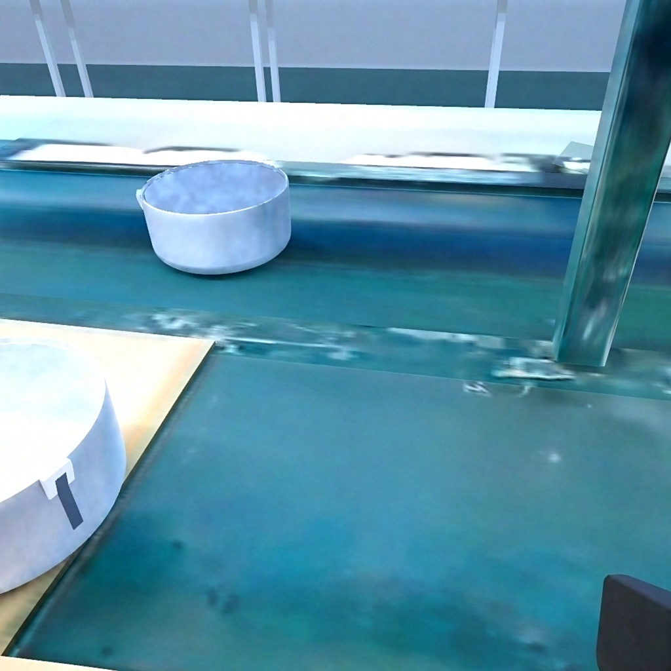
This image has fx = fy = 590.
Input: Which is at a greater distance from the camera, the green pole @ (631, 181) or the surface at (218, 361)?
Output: the surface at (218, 361)
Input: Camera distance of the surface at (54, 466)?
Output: 329 mm
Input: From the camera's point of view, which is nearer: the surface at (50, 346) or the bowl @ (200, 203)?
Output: the surface at (50, 346)
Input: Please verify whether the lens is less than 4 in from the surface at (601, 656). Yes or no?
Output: yes
